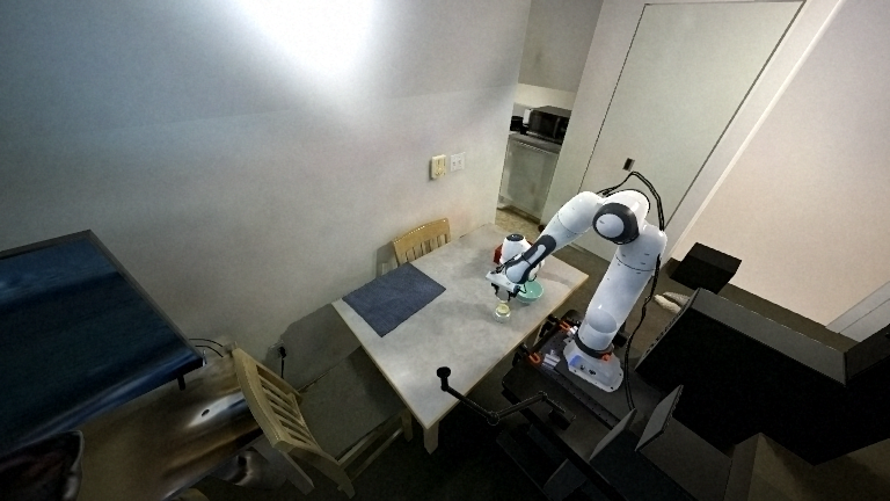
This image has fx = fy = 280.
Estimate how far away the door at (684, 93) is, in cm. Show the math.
True span: about 83.8 cm
Opposite edges: (627, 58), (728, 120)
Apparent span = sqrt((728 - 627)^2 + (120 - 58)^2) = 119 px
Depth = focal length * true span / apparent span = 280 * 83.8 / 119 = 197.2 cm
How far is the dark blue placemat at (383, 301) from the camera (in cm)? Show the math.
True span: about 41.2 cm
Opposite edges: (362, 317), (423, 272)
Apparent span = sqrt((423 - 362)^2 + (317 - 272)^2) = 76 px
Depth = focal length * true span / apparent span = 280 * 41.2 / 76 = 151.8 cm
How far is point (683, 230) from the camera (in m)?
2.320
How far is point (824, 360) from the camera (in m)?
0.781
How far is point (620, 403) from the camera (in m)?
1.019
